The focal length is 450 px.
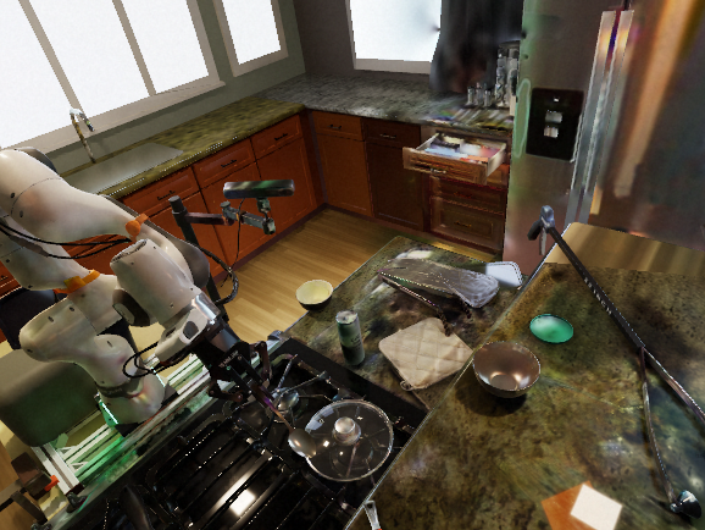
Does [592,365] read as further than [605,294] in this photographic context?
No

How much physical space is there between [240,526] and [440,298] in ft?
2.637

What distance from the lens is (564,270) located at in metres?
1.132

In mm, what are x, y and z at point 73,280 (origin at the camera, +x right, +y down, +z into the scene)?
(-614, 35, 993)

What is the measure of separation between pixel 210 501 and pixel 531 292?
85.8 cm

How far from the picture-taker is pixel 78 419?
4.057ft

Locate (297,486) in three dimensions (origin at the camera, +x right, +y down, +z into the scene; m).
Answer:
(-0.117, 0.467, 0.940)

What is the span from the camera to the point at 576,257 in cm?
114.2

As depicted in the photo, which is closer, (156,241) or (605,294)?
(156,241)

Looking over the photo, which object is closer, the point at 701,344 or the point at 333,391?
the point at 701,344

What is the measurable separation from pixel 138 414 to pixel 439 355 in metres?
0.812

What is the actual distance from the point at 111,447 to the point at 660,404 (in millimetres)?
1247

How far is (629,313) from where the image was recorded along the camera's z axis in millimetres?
991

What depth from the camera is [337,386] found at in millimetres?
1104

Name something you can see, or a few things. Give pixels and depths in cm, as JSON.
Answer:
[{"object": "stove grate", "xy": [227, 406], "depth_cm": 110.2}, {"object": "spoon", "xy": [304, 441], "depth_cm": 79.0}, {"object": "quilted pot holder", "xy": [411, 351], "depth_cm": 119.6}, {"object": "glass pan lid", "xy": [360, 452], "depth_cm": 89.7}]

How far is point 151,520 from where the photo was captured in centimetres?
92.3

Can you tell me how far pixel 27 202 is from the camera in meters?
0.770

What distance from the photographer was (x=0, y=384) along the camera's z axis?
1109 millimetres
